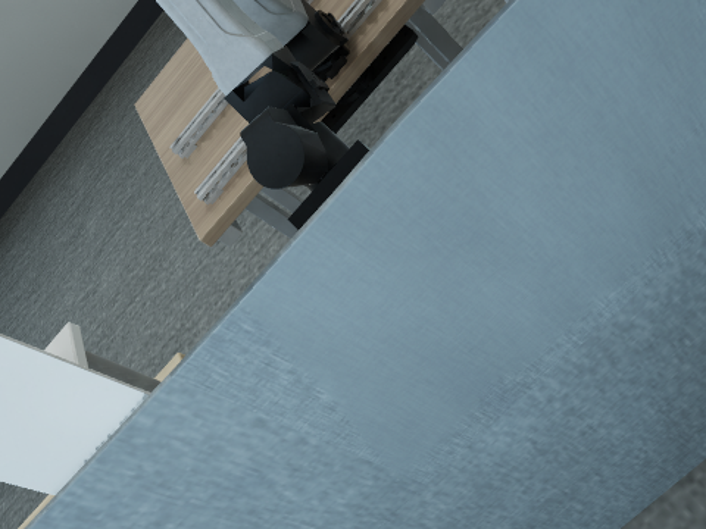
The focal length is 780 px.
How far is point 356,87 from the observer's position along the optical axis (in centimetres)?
101.8

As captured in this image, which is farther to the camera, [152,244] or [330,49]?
[152,244]

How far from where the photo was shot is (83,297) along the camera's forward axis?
250.2cm

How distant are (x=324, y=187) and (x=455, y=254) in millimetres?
124

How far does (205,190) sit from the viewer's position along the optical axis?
1.041 meters

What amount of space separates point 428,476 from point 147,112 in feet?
2.651

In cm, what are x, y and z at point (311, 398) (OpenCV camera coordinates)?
(-3.8, 12.1, 70.1)

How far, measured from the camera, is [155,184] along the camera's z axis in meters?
2.512

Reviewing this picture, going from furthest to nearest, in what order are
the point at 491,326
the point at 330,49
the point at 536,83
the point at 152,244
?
the point at 152,244, the point at 330,49, the point at 491,326, the point at 536,83

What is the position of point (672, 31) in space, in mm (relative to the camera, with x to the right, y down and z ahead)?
(245, -179, 610)

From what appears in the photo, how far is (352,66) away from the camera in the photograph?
0.988 meters

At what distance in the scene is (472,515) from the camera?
93.6cm

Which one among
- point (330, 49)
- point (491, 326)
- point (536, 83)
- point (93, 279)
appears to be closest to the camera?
point (536, 83)

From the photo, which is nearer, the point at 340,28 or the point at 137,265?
the point at 340,28

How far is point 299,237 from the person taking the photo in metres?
0.588

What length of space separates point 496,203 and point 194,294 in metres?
1.547

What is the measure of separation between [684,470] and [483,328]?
0.528 m

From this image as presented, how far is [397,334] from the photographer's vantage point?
69.4 cm

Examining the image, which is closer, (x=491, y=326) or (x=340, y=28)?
(x=491, y=326)

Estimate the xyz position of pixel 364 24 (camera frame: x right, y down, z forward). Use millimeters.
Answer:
(14, -309, 1006)

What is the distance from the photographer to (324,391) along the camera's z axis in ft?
2.304

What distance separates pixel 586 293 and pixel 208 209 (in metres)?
0.527

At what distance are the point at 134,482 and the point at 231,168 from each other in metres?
0.489
